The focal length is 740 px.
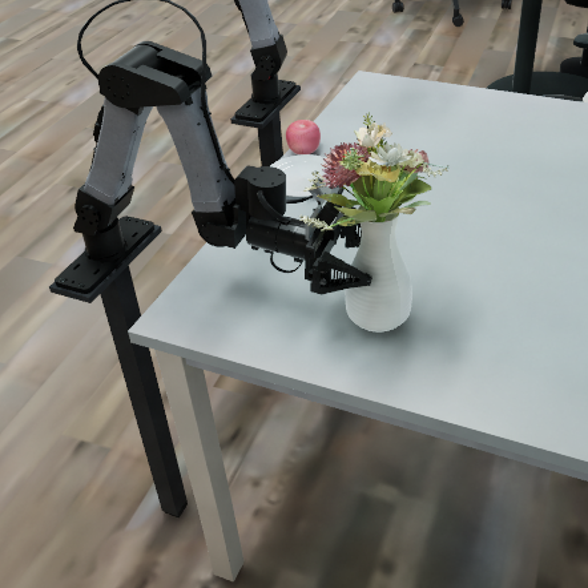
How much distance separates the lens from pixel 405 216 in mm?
1361

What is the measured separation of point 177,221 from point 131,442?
95.2 cm

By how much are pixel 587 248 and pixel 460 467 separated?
76.1 centimetres

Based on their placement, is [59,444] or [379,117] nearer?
[379,117]

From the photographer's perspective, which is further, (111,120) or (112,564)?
(112,564)

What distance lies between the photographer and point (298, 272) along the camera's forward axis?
1.259 metres

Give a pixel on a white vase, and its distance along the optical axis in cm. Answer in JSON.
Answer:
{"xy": [379, 307], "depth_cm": 108.2}

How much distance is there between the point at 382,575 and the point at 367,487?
216mm

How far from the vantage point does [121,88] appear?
101.1cm

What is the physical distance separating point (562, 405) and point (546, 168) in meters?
0.621

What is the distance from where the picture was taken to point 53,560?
68.35 inches

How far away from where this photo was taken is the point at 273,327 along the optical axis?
1.161m

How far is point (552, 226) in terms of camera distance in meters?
1.307

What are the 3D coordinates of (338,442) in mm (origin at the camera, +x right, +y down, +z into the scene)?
(114, 369, 1906)

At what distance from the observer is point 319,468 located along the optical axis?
6.077 feet

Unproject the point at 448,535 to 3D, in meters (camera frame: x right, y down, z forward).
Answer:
(0.348, 0.537, 1.694)

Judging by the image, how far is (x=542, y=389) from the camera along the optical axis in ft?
3.376

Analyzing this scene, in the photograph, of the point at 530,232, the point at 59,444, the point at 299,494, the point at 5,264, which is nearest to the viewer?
the point at 530,232
